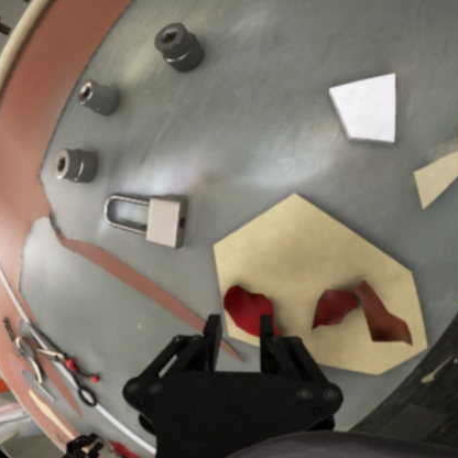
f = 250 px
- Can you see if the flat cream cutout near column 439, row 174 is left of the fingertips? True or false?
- False.
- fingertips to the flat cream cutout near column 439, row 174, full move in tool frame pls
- Right: 17.8 cm; up: 9.6 cm; forward: 5.7 cm.
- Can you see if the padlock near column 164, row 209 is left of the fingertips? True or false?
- True.
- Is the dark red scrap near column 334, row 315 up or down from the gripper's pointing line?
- Down.
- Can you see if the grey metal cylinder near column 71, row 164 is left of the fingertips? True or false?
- True.
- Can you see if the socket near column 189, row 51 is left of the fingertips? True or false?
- True.
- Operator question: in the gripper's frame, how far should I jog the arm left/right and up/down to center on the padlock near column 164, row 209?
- Left: 7.6 cm; up: 5.9 cm.
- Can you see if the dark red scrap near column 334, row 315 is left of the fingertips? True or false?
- False.
